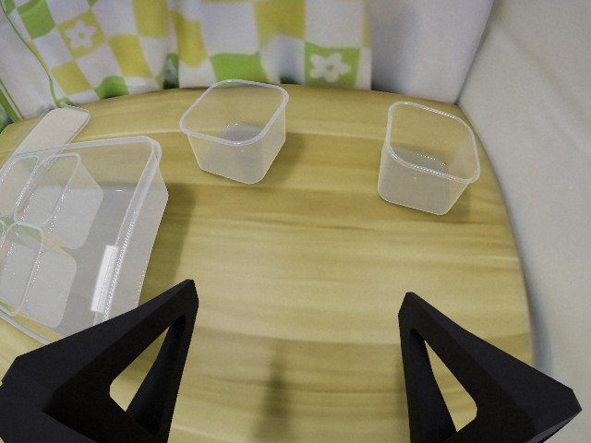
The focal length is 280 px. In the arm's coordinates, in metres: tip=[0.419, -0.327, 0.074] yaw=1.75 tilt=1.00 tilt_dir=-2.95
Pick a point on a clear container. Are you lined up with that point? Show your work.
Clear container: at (53, 185)
Where the gripper would land if it went straight down: (300, 328)
Error right in the image ≈ -0.301 m
Error up in the image ≈ 0.113 m
Image right, in the arm's axes = (cos(yaw), sin(yaw)) = (cos(1.75), sin(1.75)) = (-0.178, 0.984)
Image up, in the arm's axes = (-sin(yaw), cos(yaw)) = (-0.984, -0.178)
Move = error right × image right + error up × image up = -0.301 × (-0.178, 0.984) + 0.113 × (-0.984, -0.178) = (-0.058, -0.316) m
Target = tip + move = (0.419, -0.327) + (-0.058, -0.316) = (0.361, -0.643) m
Length of the move = √((-0.058)² + (-0.316)²) = 0.321 m
Lined up (within 0.02 m)? 0.321 ≥ 0.02, so no
